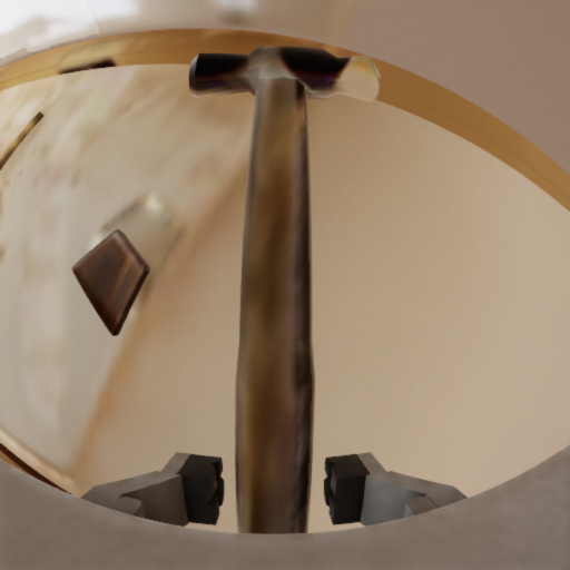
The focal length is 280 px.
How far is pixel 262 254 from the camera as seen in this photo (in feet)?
0.241

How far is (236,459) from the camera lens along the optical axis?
0.069 meters

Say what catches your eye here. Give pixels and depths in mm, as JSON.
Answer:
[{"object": "small dark brown block", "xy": [126, 268], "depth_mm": 127}, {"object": "hammer", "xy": [265, 338], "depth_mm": 71}, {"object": "long brown wooden stick", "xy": [28, 128], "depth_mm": 136}]

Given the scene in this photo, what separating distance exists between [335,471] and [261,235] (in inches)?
2.72

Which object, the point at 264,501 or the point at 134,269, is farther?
the point at 134,269

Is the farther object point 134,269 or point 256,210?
point 134,269

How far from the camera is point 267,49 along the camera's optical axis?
3.19 inches

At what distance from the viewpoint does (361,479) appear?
0.060 m

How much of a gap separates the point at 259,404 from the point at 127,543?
0.158 ft

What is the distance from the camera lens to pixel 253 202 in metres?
0.077

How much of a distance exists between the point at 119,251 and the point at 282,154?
4.01 inches

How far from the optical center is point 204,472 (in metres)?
0.062

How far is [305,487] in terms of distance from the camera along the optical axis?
6.6 centimetres

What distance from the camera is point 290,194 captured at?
76mm

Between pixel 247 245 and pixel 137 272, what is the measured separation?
8.2 cm

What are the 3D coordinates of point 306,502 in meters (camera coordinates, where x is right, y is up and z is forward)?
(0.007, -0.065, 0.065)

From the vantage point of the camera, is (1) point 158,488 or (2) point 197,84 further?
(2) point 197,84

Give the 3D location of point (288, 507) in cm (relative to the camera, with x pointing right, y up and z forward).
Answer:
(0.1, -6.4, 6.2)
